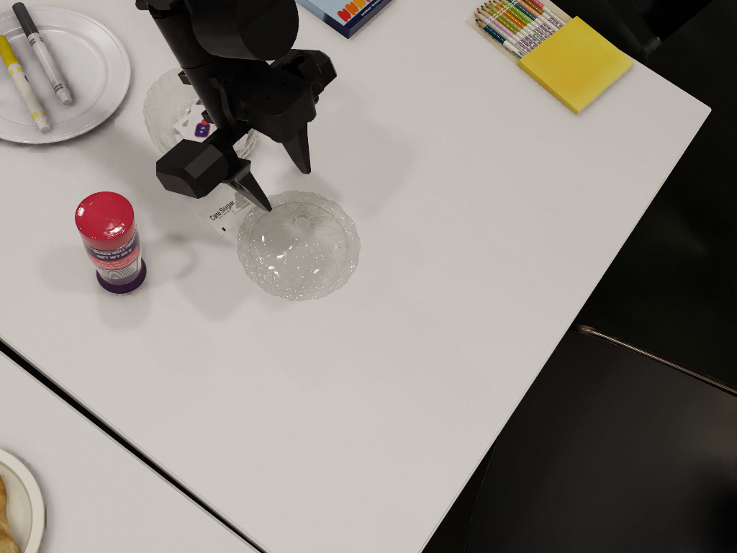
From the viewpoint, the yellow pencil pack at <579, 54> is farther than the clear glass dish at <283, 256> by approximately 19.8 cm.
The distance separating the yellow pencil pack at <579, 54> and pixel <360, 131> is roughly 31.1 cm.
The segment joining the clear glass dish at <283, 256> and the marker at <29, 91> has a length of 33.2 cm.
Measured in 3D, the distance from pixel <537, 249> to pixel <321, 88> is 33.9 cm.
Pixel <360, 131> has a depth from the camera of 91.5 cm.
